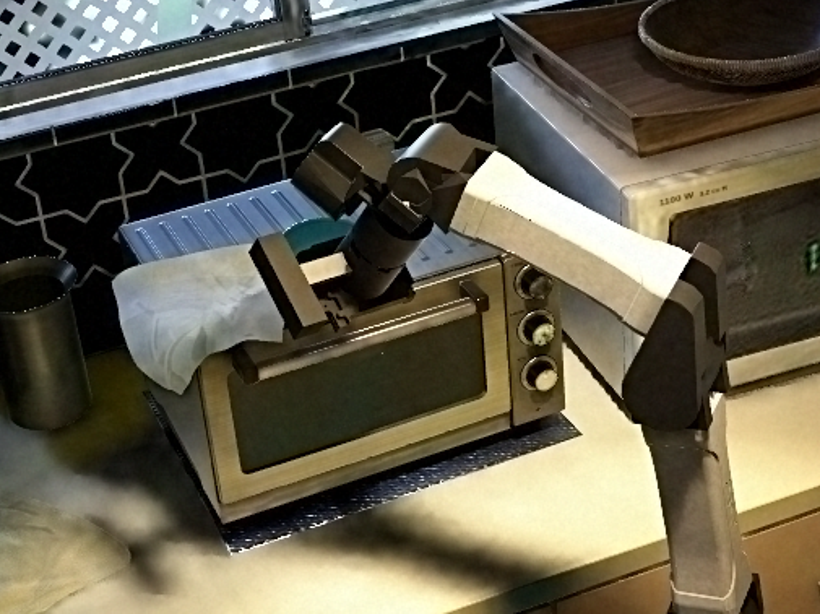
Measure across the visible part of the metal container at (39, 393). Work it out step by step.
Actual span ≈ 21.3 cm
Edges: (15, 260), (68, 423)
Span in pixels = √((68 − 15)² + (423 − 260)²) = 171 px
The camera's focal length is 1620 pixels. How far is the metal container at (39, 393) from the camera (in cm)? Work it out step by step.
Distance from the camera = focal length × actual span / span in pixels = 1620 × 21.3 / 171 = 201.8 cm
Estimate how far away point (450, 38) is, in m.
2.124
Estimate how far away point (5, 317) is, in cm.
191.5
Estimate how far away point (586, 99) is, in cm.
193.4
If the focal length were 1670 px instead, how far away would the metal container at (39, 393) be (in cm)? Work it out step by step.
Distance from the camera = focal length × actual span / span in pixels = 1670 × 21.3 / 171 = 208.0 cm
